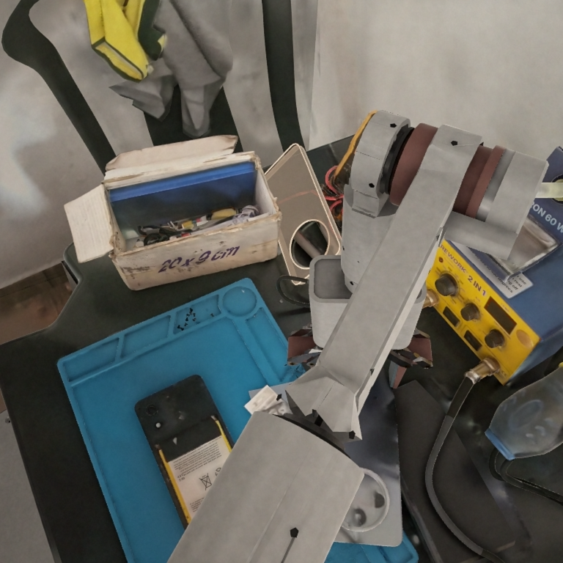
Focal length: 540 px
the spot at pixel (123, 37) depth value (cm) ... 80.6
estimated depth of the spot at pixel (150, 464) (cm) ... 54.3
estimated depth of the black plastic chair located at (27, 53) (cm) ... 76.7
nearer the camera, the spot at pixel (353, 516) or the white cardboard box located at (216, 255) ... spot at pixel (353, 516)
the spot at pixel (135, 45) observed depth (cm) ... 82.2
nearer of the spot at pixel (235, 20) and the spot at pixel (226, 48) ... spot at pixel (226, 48)
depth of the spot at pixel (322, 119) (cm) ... 143.3
